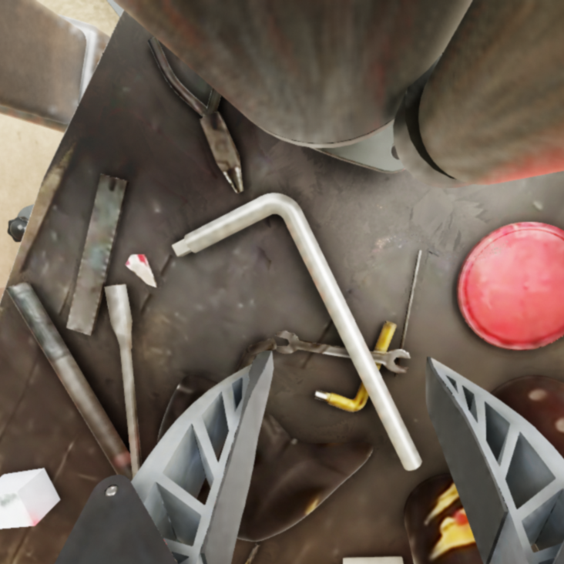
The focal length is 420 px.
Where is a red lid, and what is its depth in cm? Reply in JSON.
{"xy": [506, 285], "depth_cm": 35.4}
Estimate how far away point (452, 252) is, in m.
0.359
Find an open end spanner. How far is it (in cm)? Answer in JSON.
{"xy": [291, 337], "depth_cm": 37.5}
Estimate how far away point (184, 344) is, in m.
0.386
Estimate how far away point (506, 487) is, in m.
0.096
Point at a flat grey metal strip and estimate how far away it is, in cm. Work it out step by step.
Location: (99, 229)
Endpoints: (78, 331), (115, 177)
Size in the image = √((115 − 78)² + (331 − 177)²) = 158 px
Physical size ≈ 14.4 cm
Depth = focal length × physical size ÷ size in the image = 420 × 14.4 ÷ 158 = 38.3 cm
